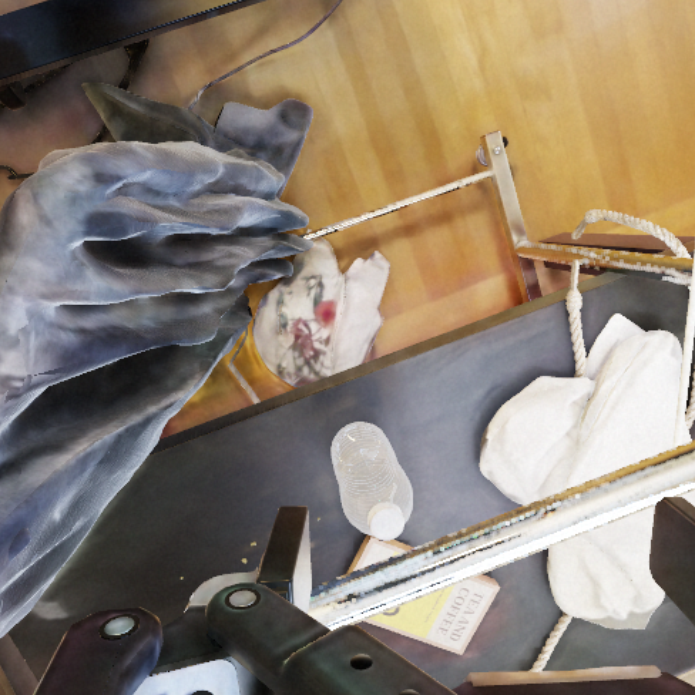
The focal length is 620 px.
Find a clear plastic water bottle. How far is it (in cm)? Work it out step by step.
Pixel: (356, 457)
Edges: (339, 488), (399, 464)
Span in the image = sqrt((399 - 339)**2 + (488 - 464)**2) = 65 px
True span ~ 5.9 cm
Depth = focal length * true span / span in the image = 620 * 5.9 / 65 = 56.3 cm
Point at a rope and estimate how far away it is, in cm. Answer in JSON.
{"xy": [608, 215], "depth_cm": 77.5}
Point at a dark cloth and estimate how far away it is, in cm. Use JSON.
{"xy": [140, 325], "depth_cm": 41.4}
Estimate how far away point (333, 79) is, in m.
1.016
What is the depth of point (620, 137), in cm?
111.8
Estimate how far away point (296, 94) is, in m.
1.012
